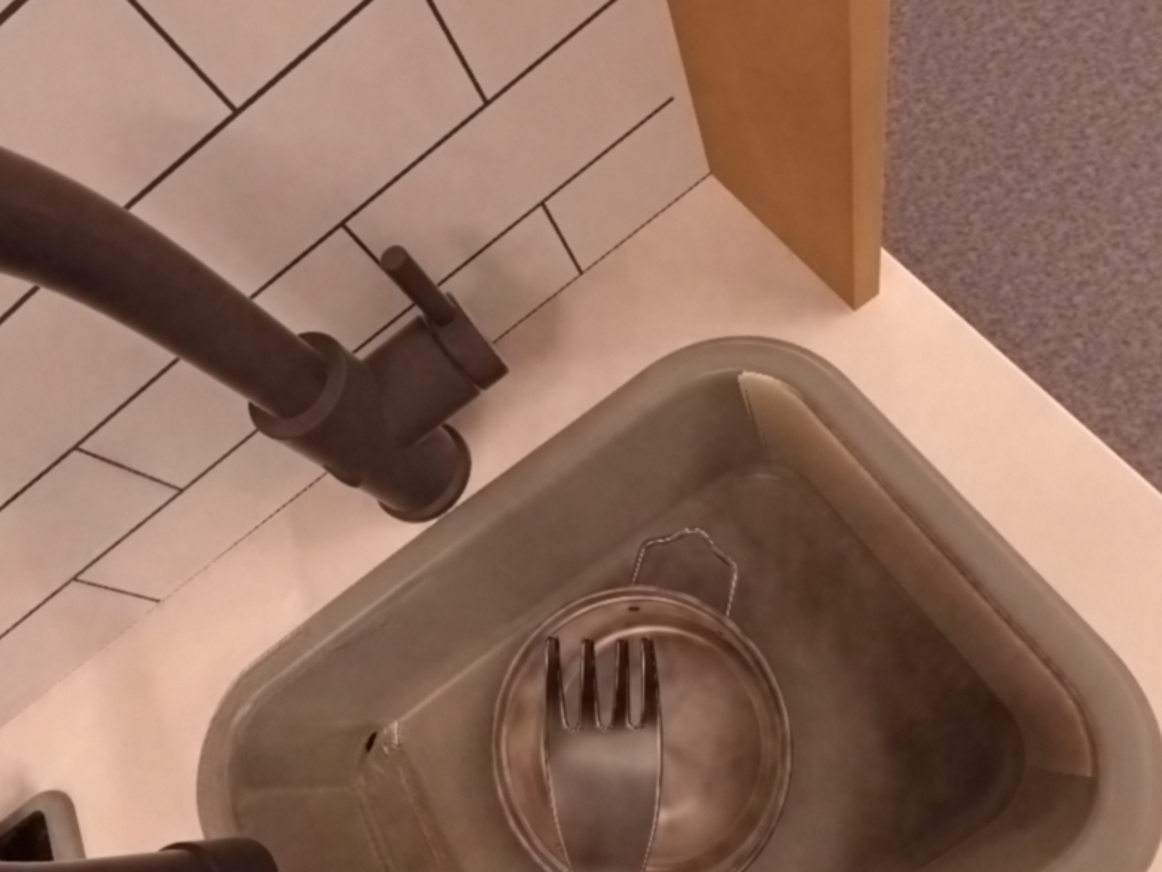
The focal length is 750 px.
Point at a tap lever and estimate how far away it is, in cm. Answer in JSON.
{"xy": [414, 281], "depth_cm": 18.9}
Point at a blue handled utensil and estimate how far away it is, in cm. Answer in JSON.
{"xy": [604, 860], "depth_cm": 14.8}
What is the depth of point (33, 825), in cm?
26.5
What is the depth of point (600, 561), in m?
0.290
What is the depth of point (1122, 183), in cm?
85.1
